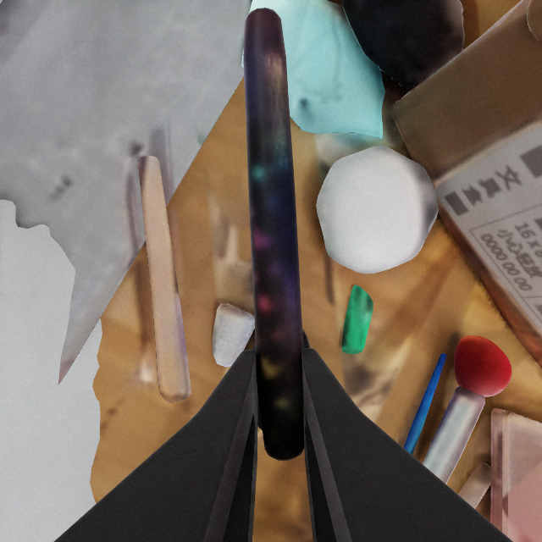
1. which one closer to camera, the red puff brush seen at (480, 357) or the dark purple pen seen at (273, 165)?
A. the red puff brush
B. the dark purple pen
B. the dark purple pen
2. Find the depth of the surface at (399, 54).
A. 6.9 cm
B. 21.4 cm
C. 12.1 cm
B. 21.4 cm
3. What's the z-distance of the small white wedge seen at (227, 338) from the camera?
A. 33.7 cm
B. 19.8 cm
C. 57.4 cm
B. 19.8 cm
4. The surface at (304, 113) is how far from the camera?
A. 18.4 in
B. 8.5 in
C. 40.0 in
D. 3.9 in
B. 8.5 in
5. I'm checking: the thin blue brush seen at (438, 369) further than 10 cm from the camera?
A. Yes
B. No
A. Yes
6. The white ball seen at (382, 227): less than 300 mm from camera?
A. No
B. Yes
B. Yes
